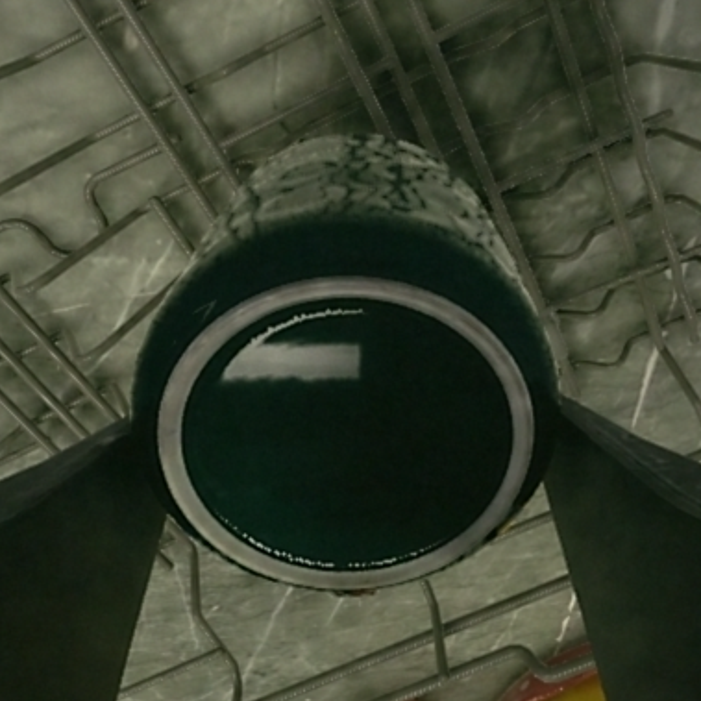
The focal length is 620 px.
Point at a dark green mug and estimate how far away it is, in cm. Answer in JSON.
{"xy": [344, 361], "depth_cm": 10.8}
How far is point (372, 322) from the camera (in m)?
0.105
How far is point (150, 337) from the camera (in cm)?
10.7
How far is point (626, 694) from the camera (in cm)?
10.2
